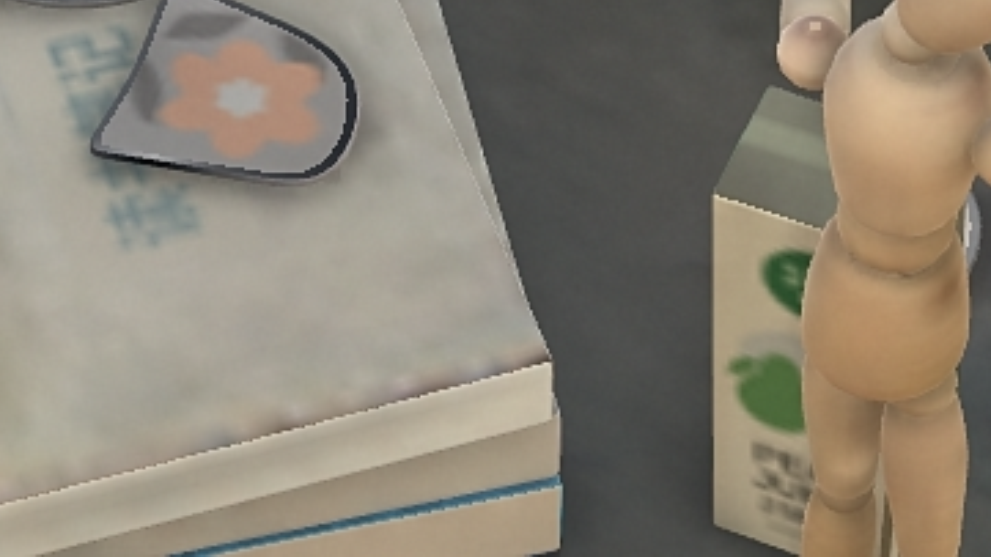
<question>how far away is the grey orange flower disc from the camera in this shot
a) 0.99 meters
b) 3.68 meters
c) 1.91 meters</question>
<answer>c</answer>
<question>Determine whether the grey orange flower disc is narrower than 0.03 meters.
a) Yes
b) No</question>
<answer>b</answer>
